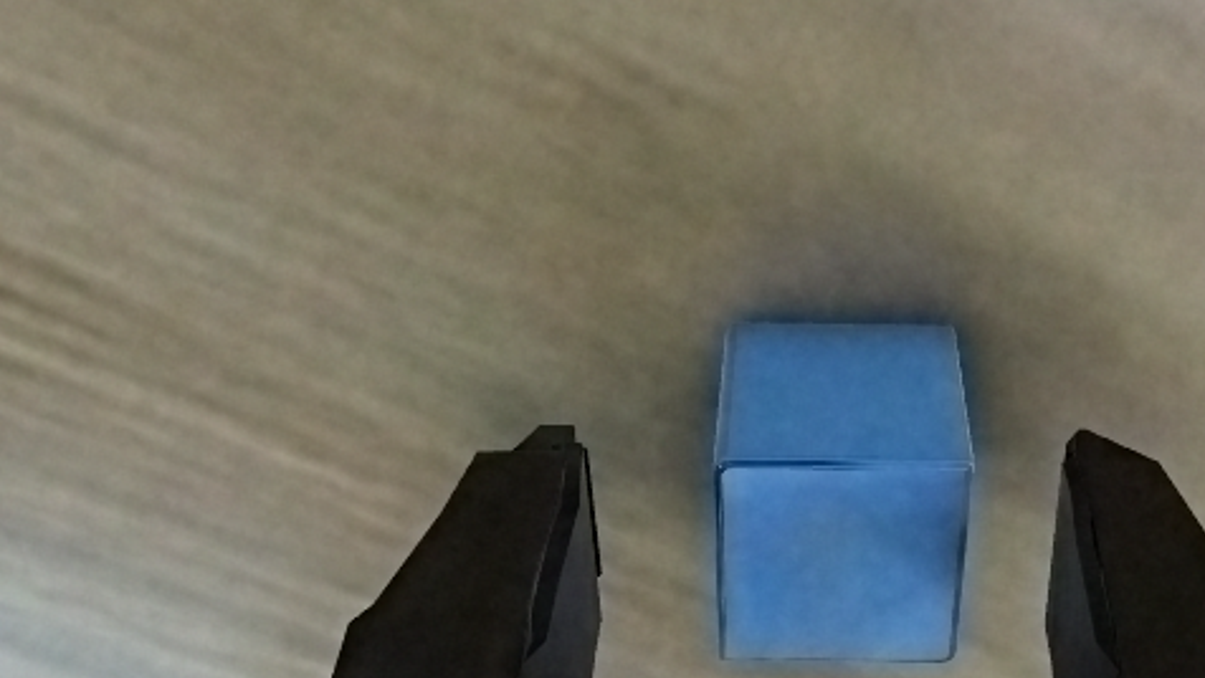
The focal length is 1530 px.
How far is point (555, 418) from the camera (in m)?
0.195
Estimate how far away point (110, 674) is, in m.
0.221
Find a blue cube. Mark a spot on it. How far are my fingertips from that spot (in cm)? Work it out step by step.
Where the fingertips would meet: at (824, 517), depth ≈ 17.2 cm
Blue cube: at (803, 441), depth ≈ 16.6 cm
Forward = object depth - fingertip depth = 16.6 - 17.2 = -0.6 cm
Right of the fingertips ≈ -0.2 cm
Down from the fingertips ≈ -0.9 cm
Straight-line distance = sqrt(forward^2 + right^2 + down^2) = sqrt((-0.6)^2 + (-0.2)^2 + (-0.9)^2) = 1.1 cm
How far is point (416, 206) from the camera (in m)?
0.178
